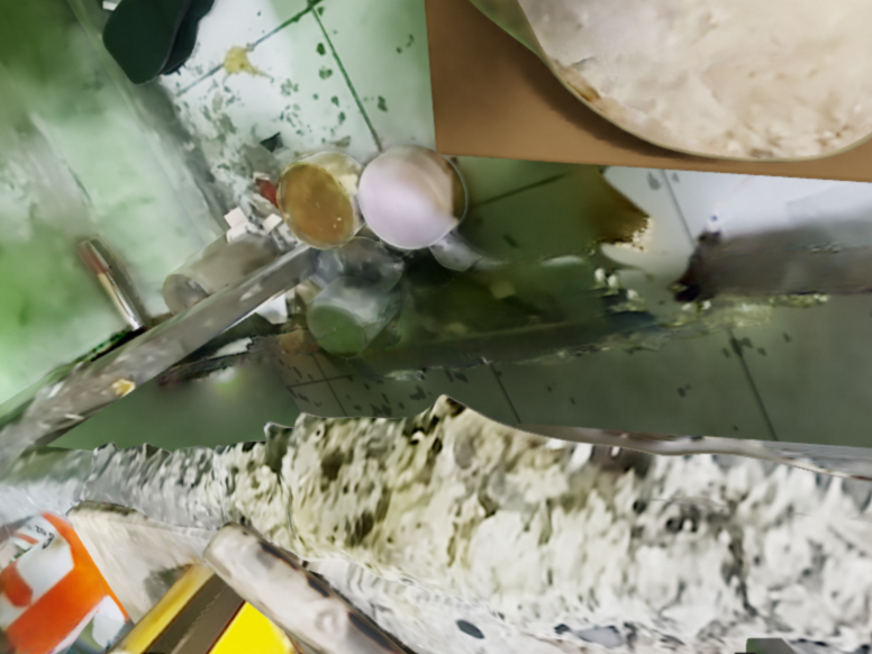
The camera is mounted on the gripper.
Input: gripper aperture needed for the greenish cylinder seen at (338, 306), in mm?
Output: 108 millimeters.
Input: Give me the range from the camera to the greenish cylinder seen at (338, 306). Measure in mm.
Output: 893 millimeters.
